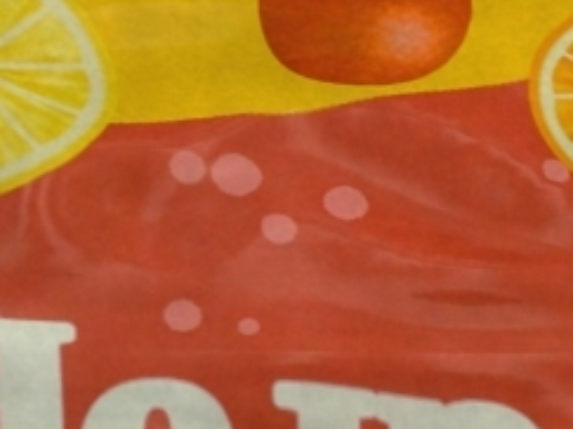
**Give me the depth of the spot at (364,93). [m] Just the number.**
0.518

**Say the depth of the spot at (460,81). [m] Just the number.**
0.522

**From where this photo was taken, how far away is the spot at (36,291)? [m] Just the number.**
0.503

**Quick one: depth of the spot at (109,326)? [m] Just the number.**
0.502

**How far from the spot at (211,312) is the spot at (156,48)? [m] Just the number.**
0.033

**Length of the straight line joining the spot at (314,352) and the spot at (36,291)? [m] Just the number.**
0.027

**Say the depth of the spot at (211,312). [m] Just the number.**
0.504

**what depth is the spot at (314,352) at
[m] Just the number.**
0.502

